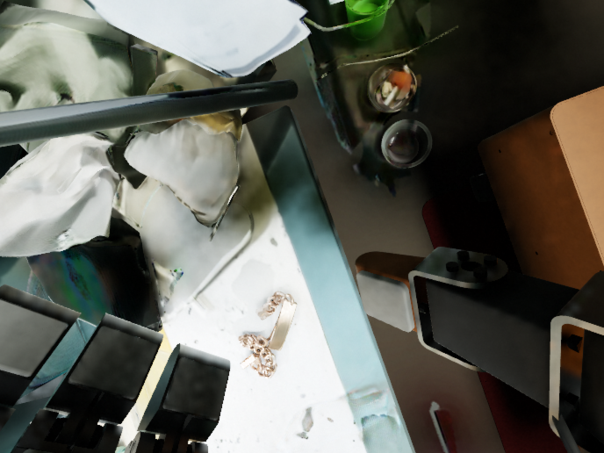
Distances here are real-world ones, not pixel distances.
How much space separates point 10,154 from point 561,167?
46.0 cm

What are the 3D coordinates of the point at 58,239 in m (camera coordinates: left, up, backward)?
(0.173, -0.008, -0.193)

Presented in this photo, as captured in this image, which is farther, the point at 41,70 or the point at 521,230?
the point at 521,230

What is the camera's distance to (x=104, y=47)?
0.621ft

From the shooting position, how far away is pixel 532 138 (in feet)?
0.900

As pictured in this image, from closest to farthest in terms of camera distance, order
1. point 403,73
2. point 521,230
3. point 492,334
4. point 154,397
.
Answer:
1. point 492,334
2. point 154,397
3. point 521,230
4. point 403,73

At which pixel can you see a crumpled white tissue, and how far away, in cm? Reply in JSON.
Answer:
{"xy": [20, 209], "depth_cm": 16.0}

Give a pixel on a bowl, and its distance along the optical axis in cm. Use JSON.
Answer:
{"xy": [398, 149], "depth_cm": 57.0}

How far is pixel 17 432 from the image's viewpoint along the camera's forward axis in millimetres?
226

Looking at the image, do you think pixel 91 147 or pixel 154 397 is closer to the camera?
pixel 154 397

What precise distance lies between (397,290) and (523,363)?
0.132 feet

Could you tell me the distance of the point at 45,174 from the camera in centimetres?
16.1

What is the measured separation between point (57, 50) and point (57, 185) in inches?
3.79

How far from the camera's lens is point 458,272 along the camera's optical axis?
0.092m

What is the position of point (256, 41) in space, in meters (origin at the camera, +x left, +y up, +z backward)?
(0.030, 0.123, -0.179)

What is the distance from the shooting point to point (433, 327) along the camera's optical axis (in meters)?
0.106

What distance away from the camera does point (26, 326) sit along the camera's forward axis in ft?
0.335

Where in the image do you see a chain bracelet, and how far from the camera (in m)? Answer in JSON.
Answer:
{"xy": [280, 328], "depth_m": 0.218}

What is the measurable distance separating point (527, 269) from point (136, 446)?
460mm

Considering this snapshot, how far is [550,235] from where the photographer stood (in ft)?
0.993
